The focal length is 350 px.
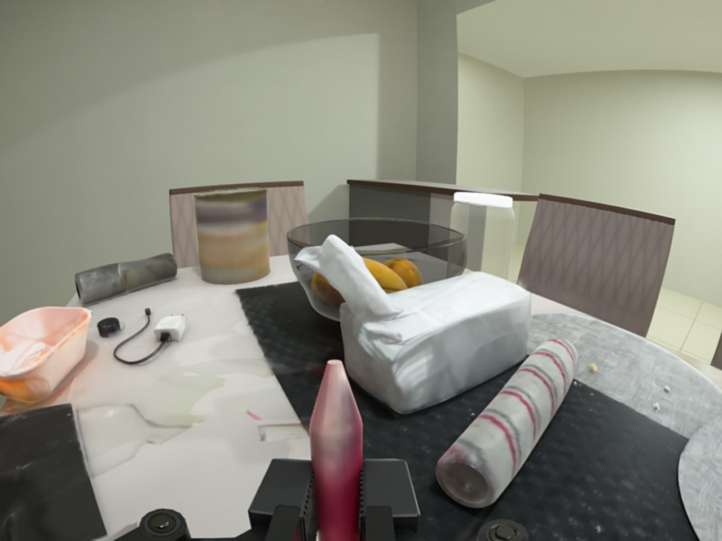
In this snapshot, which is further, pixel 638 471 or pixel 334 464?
pixel 638 471

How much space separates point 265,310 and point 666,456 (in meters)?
0.585

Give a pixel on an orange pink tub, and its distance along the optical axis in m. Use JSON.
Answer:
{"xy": [52, 349], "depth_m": 0.275}

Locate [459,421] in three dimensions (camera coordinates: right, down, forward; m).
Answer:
(0.096, 0.146, 0.306)

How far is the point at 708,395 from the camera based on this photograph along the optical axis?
26.9 centimetres

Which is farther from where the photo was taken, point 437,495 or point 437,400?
point 437,400

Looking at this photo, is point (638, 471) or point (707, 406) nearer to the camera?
point (638, 471)

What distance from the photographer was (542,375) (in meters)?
0.278

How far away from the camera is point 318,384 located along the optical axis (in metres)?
0.367

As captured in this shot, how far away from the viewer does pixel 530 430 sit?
0.223 m

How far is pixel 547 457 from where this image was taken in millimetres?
245

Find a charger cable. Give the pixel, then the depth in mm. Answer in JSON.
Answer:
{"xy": [163, 340], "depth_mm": 419}

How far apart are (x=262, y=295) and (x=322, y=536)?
1.956 feet

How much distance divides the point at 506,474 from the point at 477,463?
2.5 centimetres

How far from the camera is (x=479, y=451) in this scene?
0.200 m

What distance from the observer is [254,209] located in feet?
2.225

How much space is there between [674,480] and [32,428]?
24.21 inches

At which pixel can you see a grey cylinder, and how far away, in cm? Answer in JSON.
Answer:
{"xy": [105, 277], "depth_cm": 55.4}

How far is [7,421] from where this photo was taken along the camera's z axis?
8.19 inches

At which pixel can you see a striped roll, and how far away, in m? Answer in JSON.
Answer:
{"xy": [467, 482], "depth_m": 0.220}

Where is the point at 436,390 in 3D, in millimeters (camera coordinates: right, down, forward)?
(73, 117, 319)
